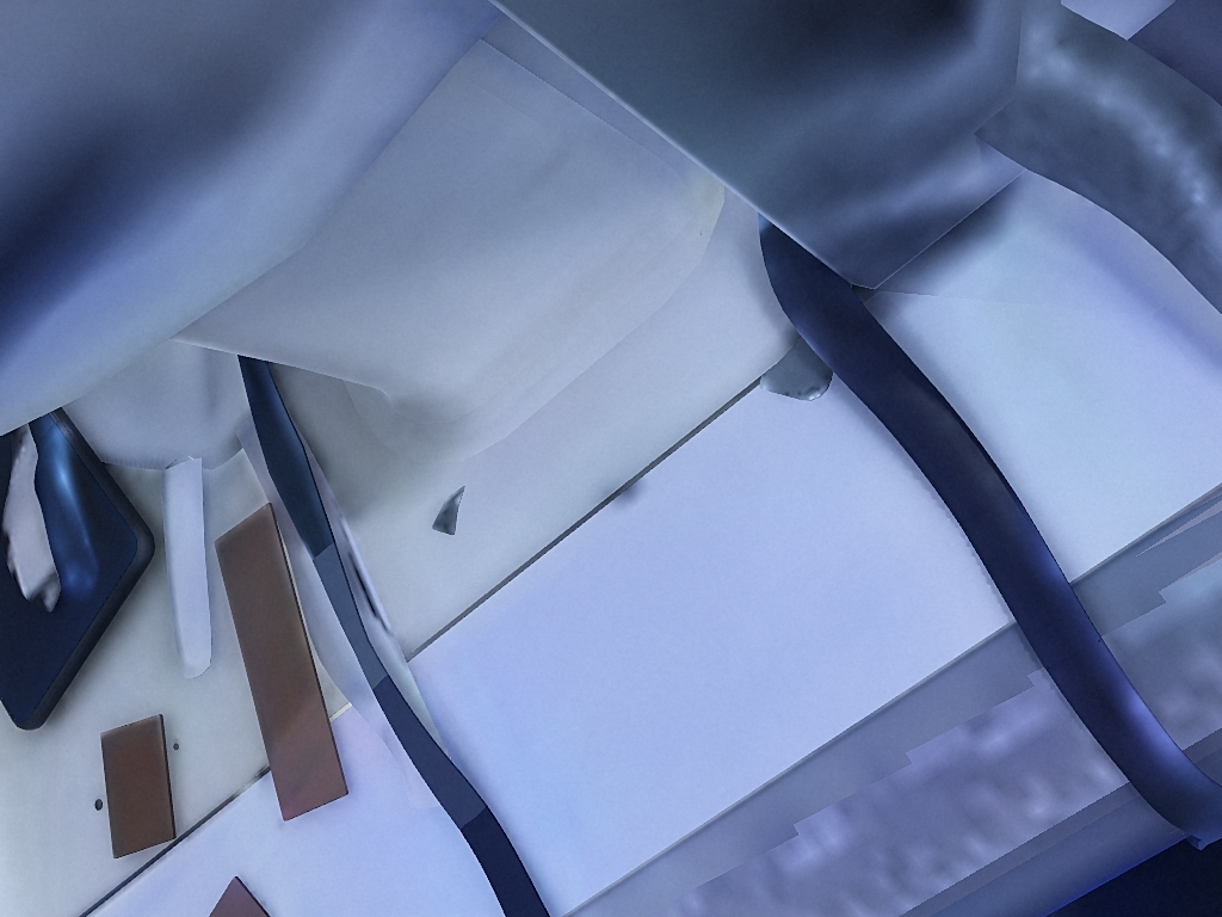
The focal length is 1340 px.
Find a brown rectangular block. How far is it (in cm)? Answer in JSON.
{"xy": [130, 759], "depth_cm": 39.1}
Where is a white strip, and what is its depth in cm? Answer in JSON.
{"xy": [190, 609], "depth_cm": 38.5}
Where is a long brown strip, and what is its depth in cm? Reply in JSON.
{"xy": [296, 690], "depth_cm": 36.1}
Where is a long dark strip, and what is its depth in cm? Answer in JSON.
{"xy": [964, 457], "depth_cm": 27.3}
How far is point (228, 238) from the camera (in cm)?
24.3
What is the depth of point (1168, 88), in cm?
24.5
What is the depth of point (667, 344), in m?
0.318
